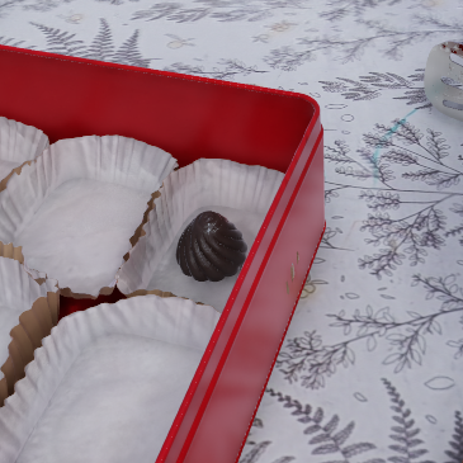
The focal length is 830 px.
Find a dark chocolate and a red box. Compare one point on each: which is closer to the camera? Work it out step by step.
Dark chocolate: pixel (222, 253), depth ≈ 33.2 cm
Red box: pixel (231, 376), depth ≈ 25.4 cm
Depths: 25.4 < 33.2
Closer to the camera: red box
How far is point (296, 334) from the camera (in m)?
0.319
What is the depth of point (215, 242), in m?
0.331
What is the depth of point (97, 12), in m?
0.516
